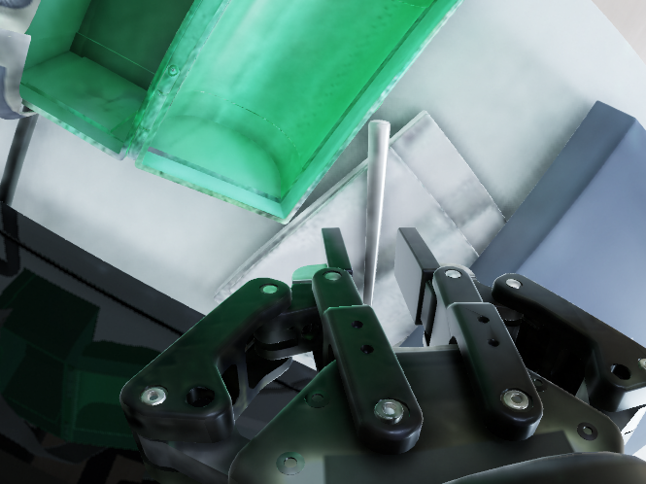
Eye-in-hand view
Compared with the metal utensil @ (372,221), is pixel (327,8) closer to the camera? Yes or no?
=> yes
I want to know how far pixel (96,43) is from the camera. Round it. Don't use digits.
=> nineteen centimetres
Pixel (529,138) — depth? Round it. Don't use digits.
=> twenty-one centimetres
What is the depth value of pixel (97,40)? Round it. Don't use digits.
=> nineteen centimetres
